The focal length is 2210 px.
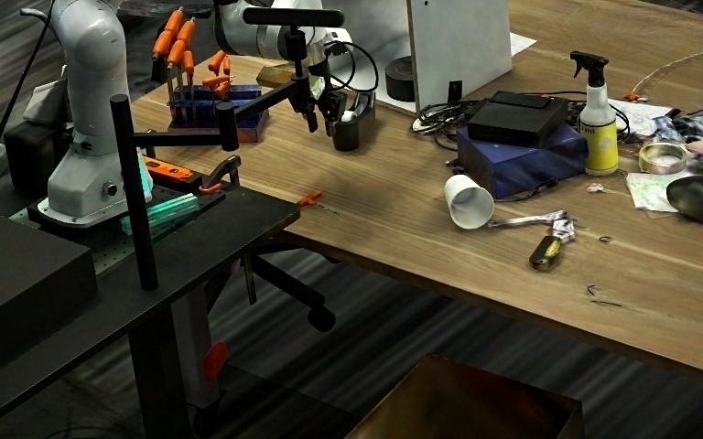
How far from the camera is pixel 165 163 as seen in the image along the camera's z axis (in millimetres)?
4265

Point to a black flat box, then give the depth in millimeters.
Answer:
(514, 114), 4361 millimeters

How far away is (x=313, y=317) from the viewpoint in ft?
17.281

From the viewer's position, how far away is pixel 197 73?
16.216 ft

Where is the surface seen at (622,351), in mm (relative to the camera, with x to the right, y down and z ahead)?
(471, 230, 3839)

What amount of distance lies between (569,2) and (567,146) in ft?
2.770

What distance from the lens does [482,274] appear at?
13.361ft

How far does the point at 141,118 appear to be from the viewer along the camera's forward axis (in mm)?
4773

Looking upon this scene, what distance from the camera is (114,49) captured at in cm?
389.6

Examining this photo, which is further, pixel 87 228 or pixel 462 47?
pixel 462 47

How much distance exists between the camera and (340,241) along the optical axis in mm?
4228

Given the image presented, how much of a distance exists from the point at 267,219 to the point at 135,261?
264 millimetres

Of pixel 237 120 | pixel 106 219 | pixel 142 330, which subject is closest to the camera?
pixel 237 120

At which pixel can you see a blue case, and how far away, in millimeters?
[499,176], 4288 millimeters

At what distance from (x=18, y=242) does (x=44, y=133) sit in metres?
0.357

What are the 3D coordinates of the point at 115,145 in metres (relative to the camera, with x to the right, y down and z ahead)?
(-0.432, -0.135, 4.050)

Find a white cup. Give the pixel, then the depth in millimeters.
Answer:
(471, 202), 4292 millimeters

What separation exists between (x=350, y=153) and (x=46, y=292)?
2.997 ft

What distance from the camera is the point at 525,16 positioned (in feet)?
16.540
